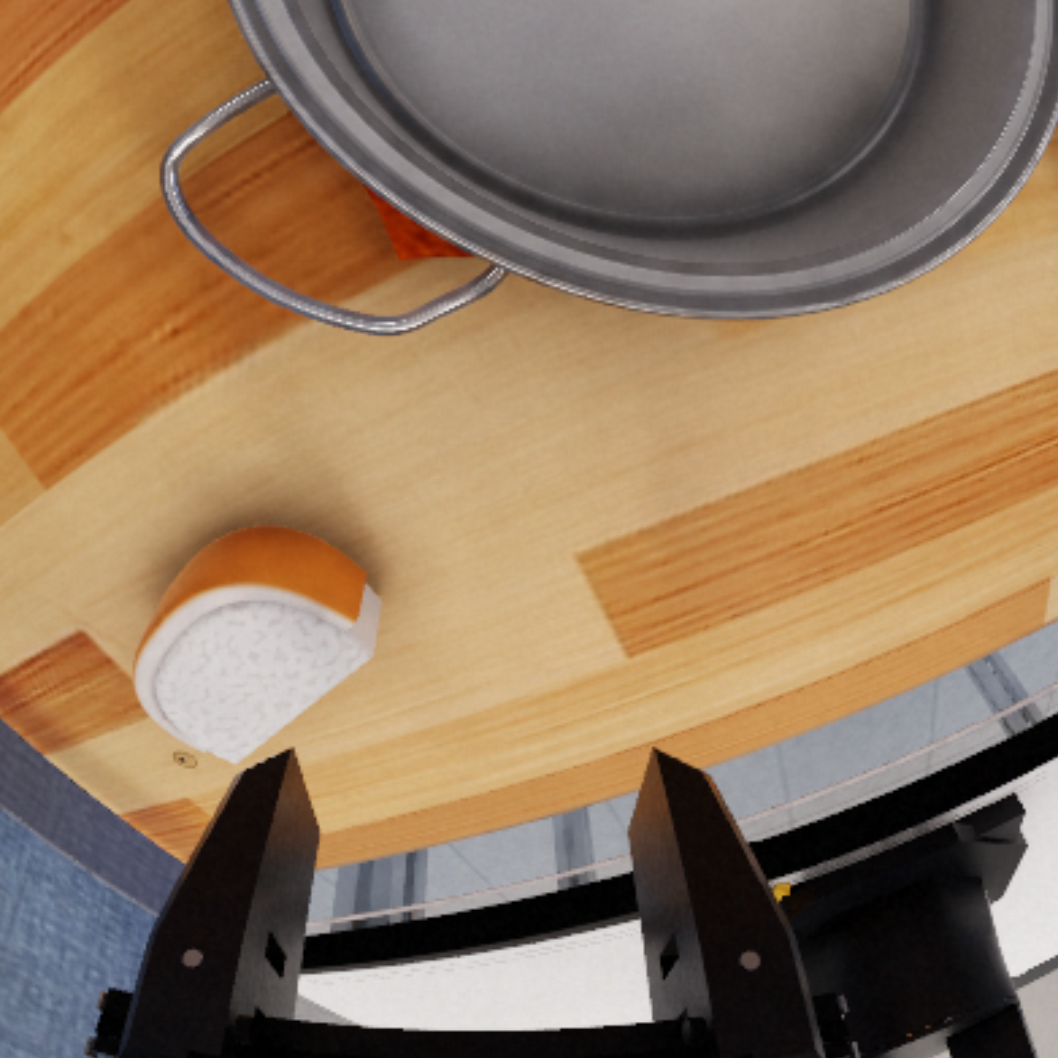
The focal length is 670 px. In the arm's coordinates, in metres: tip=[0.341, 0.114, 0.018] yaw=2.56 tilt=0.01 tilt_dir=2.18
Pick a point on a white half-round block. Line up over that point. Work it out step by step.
White half-round block: at (244, 675)
Going straight down, the gripper lands at: (473, 621)
Gap right in the image: about -0.045 m
Gap up in the image: about 0.003 m
Image right, in the arm's axes = (cos(yaw), sin(yaw)) = (cos(2.56), sin(2.56)) = (-0.836, 0.549)
Image up, in the arm's axes = (-sin(yaw), cos(yaw)) = (-0.549, -0.836)
Move = gap right * image right + gap up * image up = -0.045 * (-0.836, 0.549) + 0.003 * (-0.549, -0.836) = (0.036, -0.027) m
Goal = tip + move = (0.341, 0.114) + (0.036, -0.027) = (0.377, 0.087) m
Length of the move = sqrt(0.036^2 + (-0.027)^2) = 0.045 m
Lined up to begin with (within 0.02 m)? 0.045 >= 0.02, so no
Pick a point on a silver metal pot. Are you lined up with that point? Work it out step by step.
Silver metal pot: at (583, 77)
Going straight down, the gripper lands at: (473, 621)
Gap right in the image: about 0.016 m
Gap up in the image: about 0.105 m
Image right, in the arm's axes = (cos(yaw), sin(yaw)) = (cos(2.56), sin(2.56)) = (-0.836, 0.549)
Image up, in the arm's axes = (-sin(yaw), cos(yaw)) = (-0.549, -0.836)
Move = gap right * image right + gap up * image up = 0.016 * (-0.836, 0.549) + 0.105 * (-0.549, -0.836) = (-0.071, -0.079) m
Goal = tip + move = (0.341, 0.114) + (-0.071, -0.079) = (0.270, 0.035) m
Length of the move = sqrt((-0.071)^2 + (-0.079)^2) = 0.106 m
Lined up (within 0.02 m)? 0.106 >= 0.02, so no
